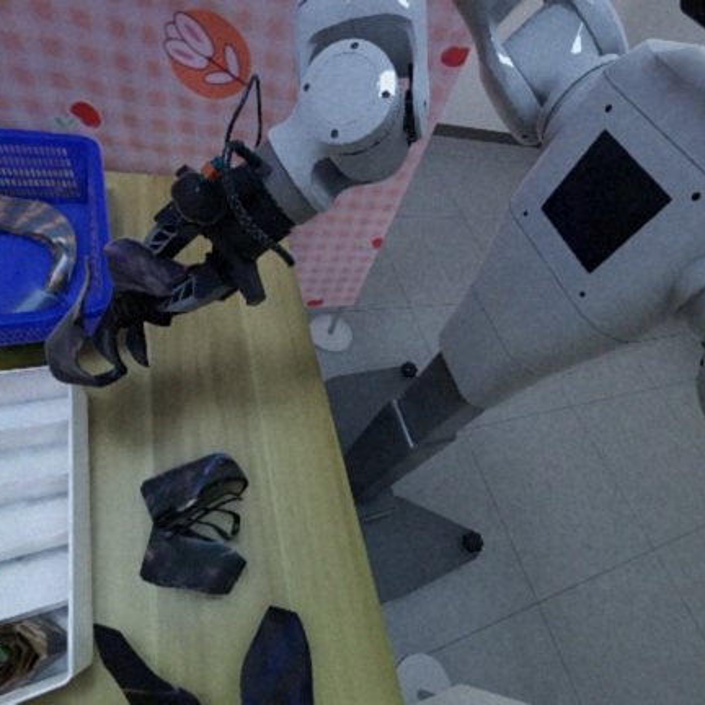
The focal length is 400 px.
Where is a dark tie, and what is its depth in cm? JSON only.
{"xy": [209, 560], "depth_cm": 45.6}
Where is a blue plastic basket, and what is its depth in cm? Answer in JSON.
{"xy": [12, 302], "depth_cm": 57.4}
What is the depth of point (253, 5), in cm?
61.8
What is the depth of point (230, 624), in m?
0.457
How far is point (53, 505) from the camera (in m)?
0.466
